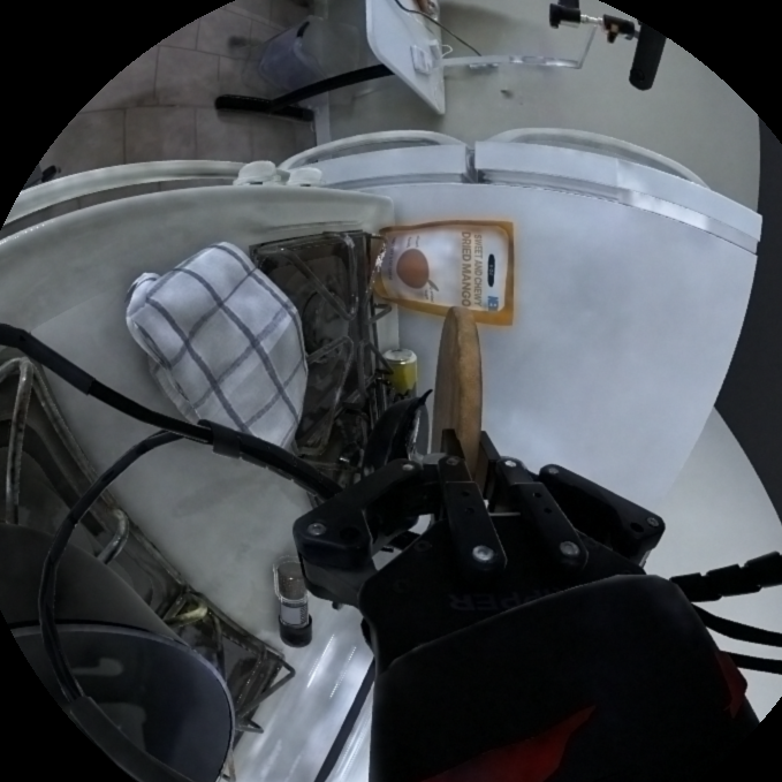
Q: Check whether the grate at 332,301 lies right of the TCP. Yes or no?
A: no
Q: How far must you still advance to be level with the white checkered towel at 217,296 (cm)?
A: ~1.3 cm
Q: How far should the hand move laterally to line up with the white checkered towel (cm)?
A: 14.1 cm left
